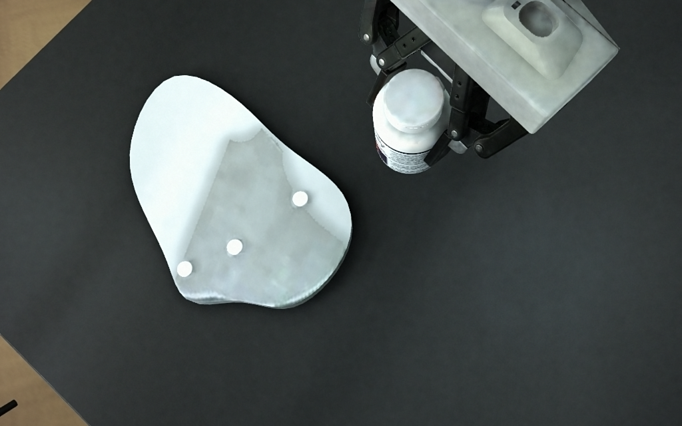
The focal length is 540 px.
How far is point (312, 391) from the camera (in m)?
0.442
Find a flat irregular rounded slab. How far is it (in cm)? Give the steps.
Location: (232, 173)
Edge pixels: (169, 269), (280, 140)
Size in pixels = √((280 - 169)² + (269 - 140)²) = 170 px
True size ≈ 15.3 cm
Distance = focal length · true size / size in pixels = 540 · 15.3 / 170 = 48.6 cm
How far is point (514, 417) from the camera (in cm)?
42.3
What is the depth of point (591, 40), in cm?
18.8
